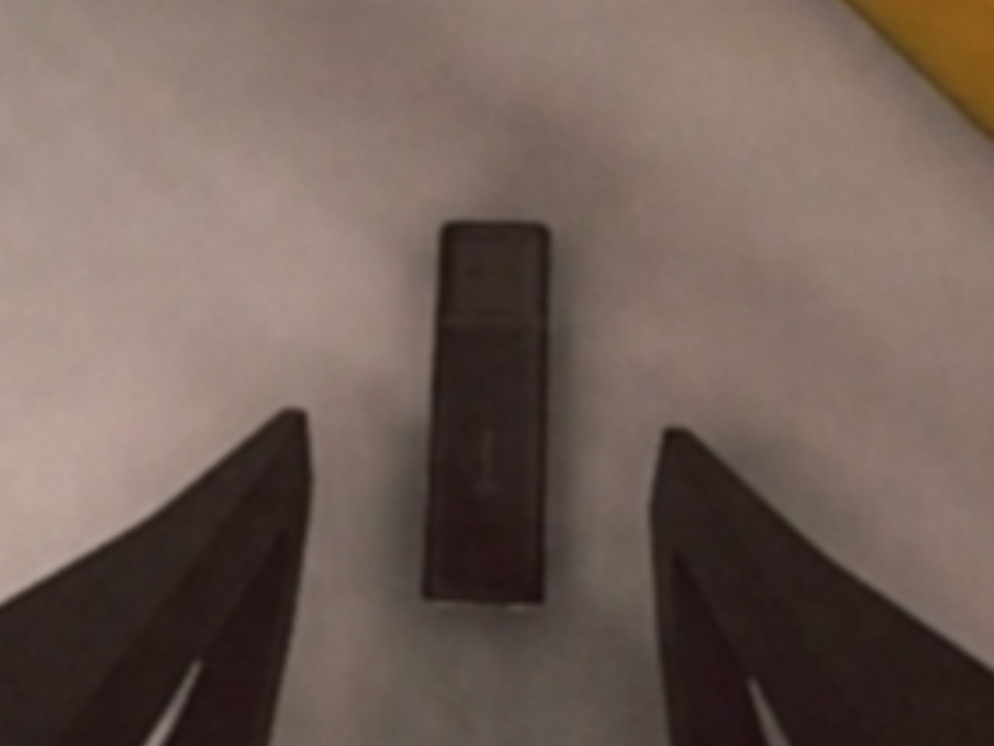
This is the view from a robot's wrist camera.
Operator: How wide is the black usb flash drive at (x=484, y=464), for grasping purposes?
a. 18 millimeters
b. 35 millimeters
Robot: a
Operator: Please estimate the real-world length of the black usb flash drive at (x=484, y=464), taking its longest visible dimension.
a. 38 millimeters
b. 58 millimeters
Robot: b
